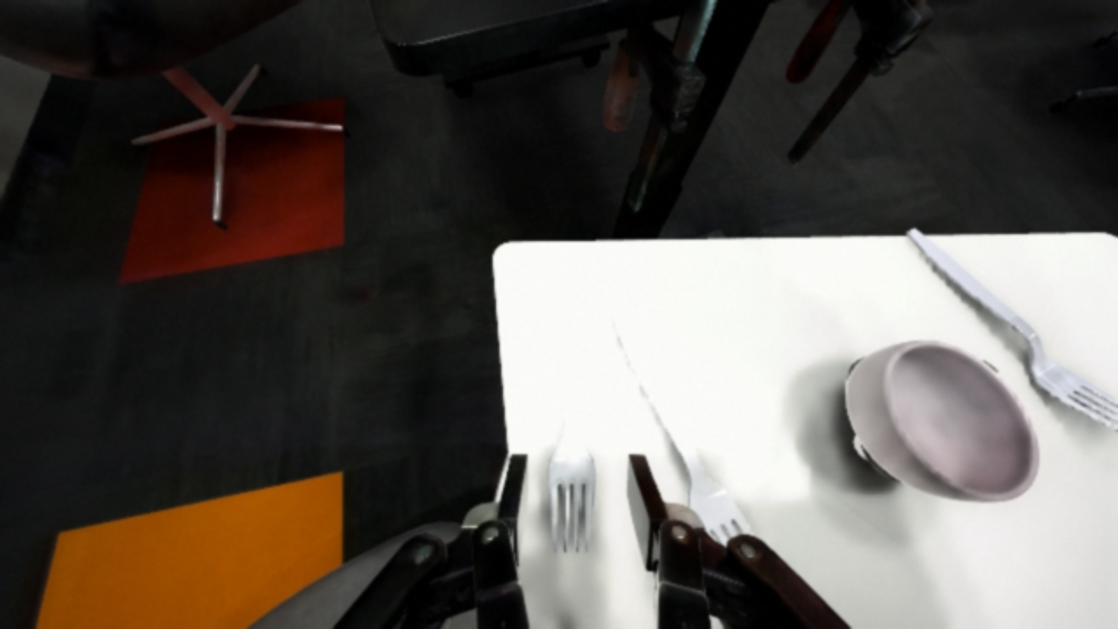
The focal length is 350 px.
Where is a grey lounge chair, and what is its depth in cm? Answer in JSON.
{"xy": [82, 28], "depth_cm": 58.1}
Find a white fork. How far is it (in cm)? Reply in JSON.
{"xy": [572, 460], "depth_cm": 18.1}
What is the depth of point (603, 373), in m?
0.215
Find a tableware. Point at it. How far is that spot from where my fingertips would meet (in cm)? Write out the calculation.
Where the fingertips would meet: pixel (576, 469), depth: about 15.6 cm
Tableware: pixel (970, 409), depth: about 18.4 cm
Forward = object depth - fingertip depth = 18.4 - 15.6 = 2.8 cm
Right of the fingertips: about 21.2 cm
Down from the fingertips: about -1.9 cm
Total distance = sqrt(forward^2 + right^2 + down^2) = sqrt(2.8^2 + 21.2^2 + (-1.9)^2) = 21.5 cm
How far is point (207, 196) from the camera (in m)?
1.061
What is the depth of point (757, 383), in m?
0.213
